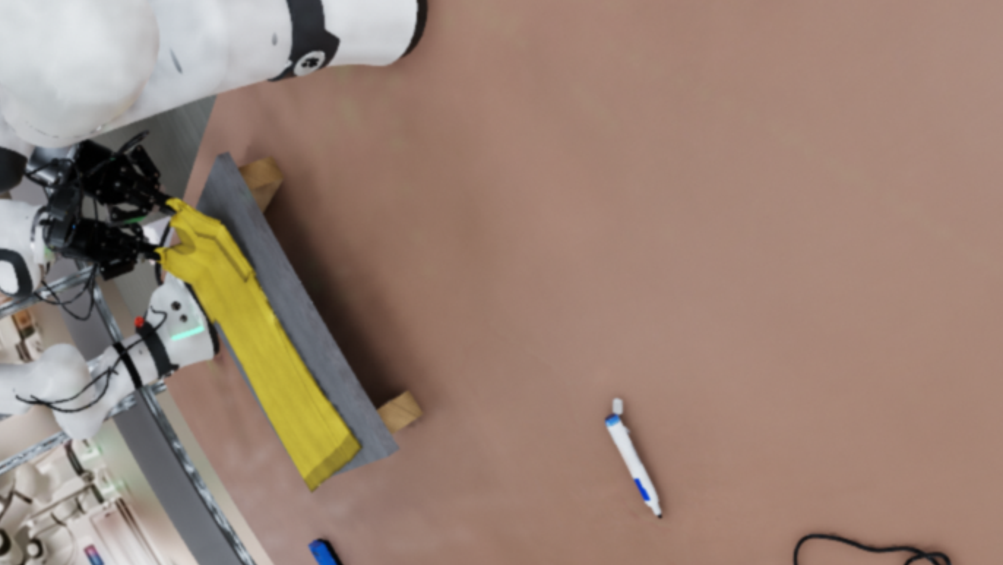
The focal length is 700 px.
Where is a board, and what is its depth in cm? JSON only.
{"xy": [250, 186], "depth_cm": 96.8}
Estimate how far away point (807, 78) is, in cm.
44.3
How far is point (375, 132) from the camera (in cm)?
81.2
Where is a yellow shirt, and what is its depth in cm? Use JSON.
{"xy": [199, 252], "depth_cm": 106.5}
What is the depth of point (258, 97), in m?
0.976
